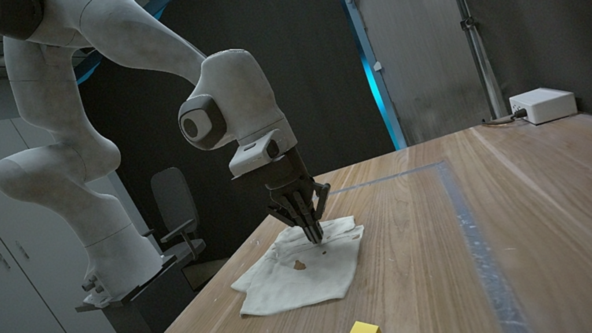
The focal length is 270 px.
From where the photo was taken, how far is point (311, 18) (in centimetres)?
187.0

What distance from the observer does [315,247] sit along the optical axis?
1.581ft

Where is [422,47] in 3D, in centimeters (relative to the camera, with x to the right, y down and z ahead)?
(81.6, -76.8, 175.8)

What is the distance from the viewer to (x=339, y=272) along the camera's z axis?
0.39 m

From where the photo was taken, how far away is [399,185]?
593 mm

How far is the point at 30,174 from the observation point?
21.58 inches

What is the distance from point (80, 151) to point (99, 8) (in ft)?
1.16

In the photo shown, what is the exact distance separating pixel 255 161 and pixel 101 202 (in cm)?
49.9

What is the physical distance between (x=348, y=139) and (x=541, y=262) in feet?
5.96

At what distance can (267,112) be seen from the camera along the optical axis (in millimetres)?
412

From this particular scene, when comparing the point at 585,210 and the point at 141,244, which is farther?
the point at 141,244

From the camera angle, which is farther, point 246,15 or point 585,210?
point 246,15

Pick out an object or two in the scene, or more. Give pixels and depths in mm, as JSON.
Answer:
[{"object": "white cloth", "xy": [269, 282], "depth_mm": 424}, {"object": "white power strip box", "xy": [533, 104], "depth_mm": 569}]

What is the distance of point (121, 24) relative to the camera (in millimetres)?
449

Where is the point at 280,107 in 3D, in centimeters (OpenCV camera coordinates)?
(-12.5, -46.3, 215.7)

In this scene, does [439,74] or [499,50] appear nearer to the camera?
[499,50]

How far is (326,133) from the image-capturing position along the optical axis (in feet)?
6.79

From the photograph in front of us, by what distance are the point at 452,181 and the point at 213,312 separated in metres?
0.47
